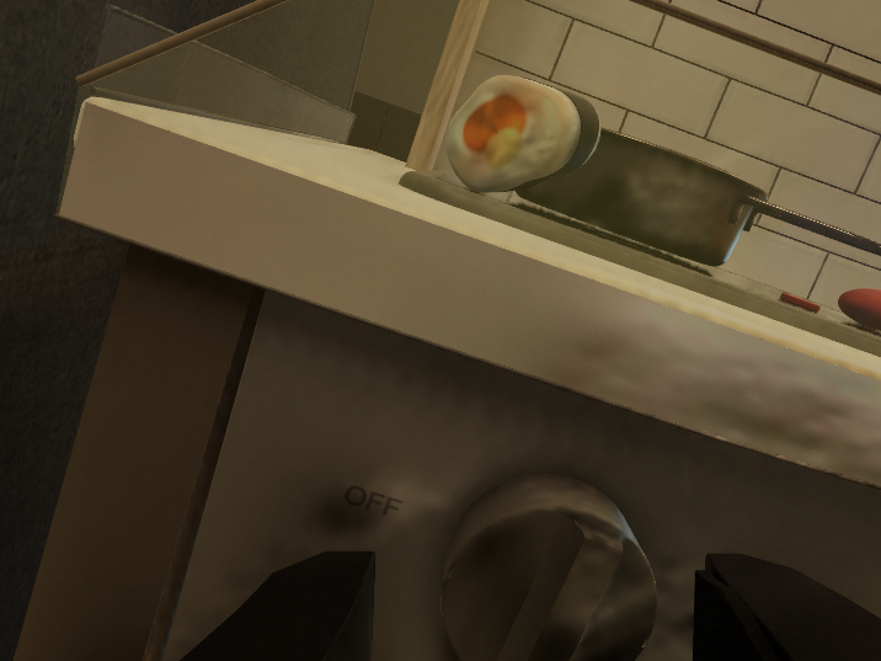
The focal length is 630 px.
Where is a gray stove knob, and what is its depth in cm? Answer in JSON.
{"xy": [533, 597], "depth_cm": 10.9}
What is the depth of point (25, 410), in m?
0.356
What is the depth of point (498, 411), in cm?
12.1
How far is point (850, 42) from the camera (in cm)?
36.8
